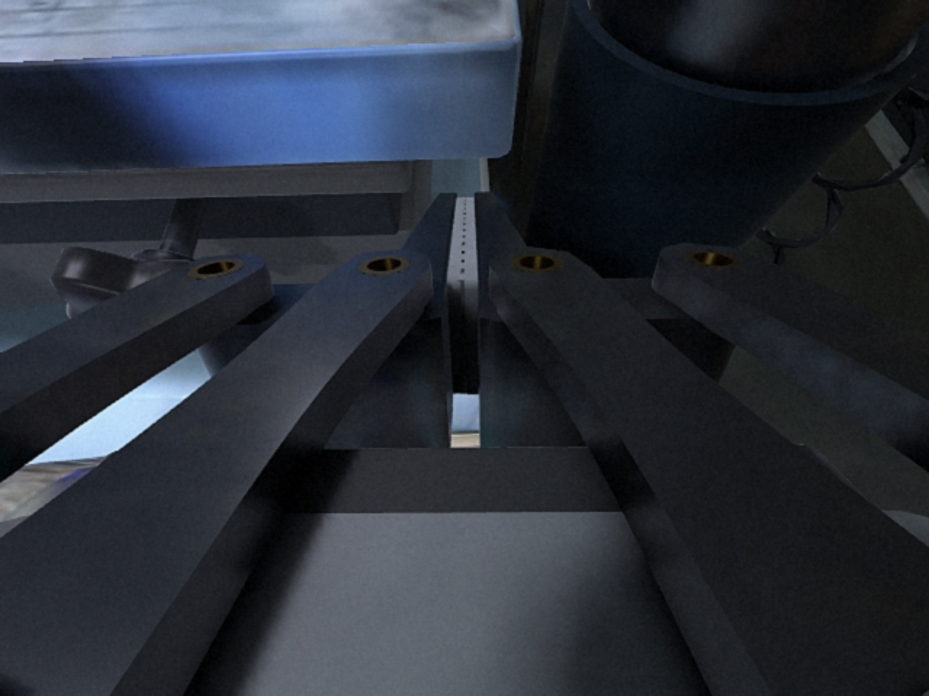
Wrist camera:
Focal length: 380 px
How far does the hand have to reach forward to get level with the spot at pixel (141,6)? Answer: 1.1cm
Fingertips: closer than 10cm to the spot at pixel (572,50)? Write 1 for yes and 0 for no. Answer: 0
Estimate the left/right move needed to align the gripper with the spot at pixel (713,45). Answer: 9.0cm right
